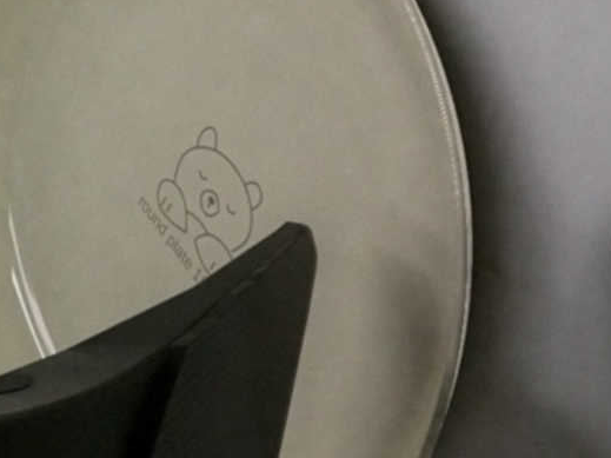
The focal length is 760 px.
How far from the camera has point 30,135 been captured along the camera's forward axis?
27.0cm

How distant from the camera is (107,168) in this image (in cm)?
25.1

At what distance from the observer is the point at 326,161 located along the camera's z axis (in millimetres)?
193

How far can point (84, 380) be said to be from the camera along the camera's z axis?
0.277 feet

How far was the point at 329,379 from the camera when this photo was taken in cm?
20.0

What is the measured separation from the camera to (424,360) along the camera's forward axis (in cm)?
17.4

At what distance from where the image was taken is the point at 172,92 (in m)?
0.228

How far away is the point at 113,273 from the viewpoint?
0.835 feet

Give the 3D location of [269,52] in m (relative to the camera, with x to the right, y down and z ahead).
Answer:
(-0.009, -0.047, 0.202)

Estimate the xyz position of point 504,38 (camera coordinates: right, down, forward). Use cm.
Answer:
(4.4, -4.2, 15.9)

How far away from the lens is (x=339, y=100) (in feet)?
0.616

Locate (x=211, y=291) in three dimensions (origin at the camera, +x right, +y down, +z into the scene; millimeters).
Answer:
(-12, 8, 114)
